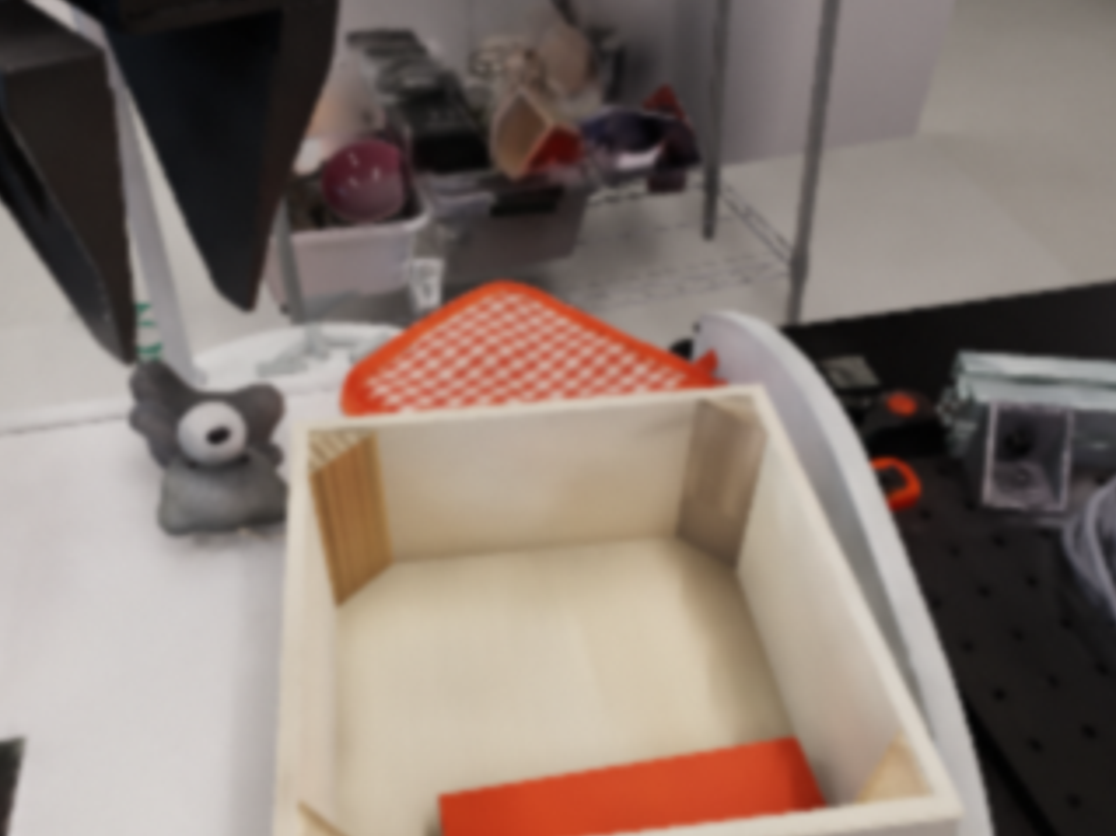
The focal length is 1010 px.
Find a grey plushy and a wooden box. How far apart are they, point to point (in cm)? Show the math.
Grey plushy: at (208, 473), depth: about 31.0 cm
Wooden box: at (571, 578), depth: about 30.9 cm
Difference in the image plane: about 11.6 cm
Depth difference = 31.0 - 30.9 = 0.1 cm
Straight-line distance = sqrt(difference in the image plane^2 + depth difference^2) = sqrt(11.6^2 + 0.1^2) = 11.6 cm
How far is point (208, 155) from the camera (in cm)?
24.8
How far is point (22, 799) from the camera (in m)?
0.261
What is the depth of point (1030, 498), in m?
0.498
